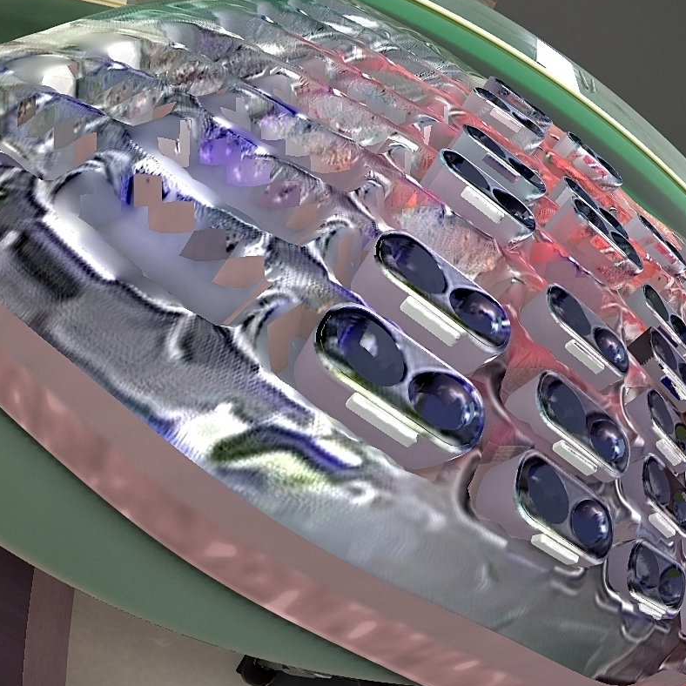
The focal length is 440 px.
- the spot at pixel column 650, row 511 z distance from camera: 139 mm
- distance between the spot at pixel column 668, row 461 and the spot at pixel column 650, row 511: 41 mm
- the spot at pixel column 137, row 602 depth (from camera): 109 mm
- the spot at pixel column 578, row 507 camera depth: 128 mm
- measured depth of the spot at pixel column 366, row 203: 151 mm
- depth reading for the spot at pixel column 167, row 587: 116 mm
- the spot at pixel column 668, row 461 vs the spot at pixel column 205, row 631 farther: the spot at pixel column 668, row 461
